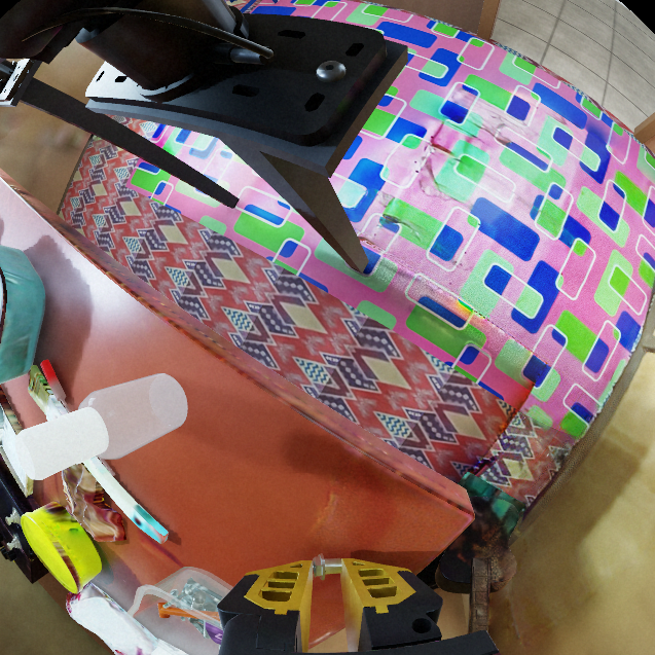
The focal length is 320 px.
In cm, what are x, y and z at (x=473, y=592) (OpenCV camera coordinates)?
(38.1, 66.4, 54.1)

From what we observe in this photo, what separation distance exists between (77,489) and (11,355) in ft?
0.38

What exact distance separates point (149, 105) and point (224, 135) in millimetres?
61

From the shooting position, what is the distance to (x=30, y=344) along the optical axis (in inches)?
6.74

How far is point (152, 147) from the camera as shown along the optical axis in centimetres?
57.0

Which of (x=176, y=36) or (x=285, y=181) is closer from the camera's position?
(x=176, y=36)

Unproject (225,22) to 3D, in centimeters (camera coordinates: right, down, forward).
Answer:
(-4.6, -14.5, 9.4)

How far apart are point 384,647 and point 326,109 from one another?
178mm

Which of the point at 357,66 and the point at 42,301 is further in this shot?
the point at 42,301

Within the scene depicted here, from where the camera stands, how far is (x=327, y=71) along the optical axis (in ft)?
0.33

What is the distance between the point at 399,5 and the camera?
2.709ft

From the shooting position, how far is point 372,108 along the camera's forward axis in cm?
11.9

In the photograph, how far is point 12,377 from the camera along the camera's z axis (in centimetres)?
16.5

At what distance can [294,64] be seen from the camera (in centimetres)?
10.6

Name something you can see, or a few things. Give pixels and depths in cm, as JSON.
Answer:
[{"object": "small translucent bottle", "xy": [132, 410], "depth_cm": 11.0}, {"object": "white brush", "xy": [142, 522], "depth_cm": 15.5}]

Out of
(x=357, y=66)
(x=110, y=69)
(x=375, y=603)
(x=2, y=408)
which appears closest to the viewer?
(x=375, y=603)

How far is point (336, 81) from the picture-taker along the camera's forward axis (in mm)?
103

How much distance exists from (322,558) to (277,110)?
7.80 inches
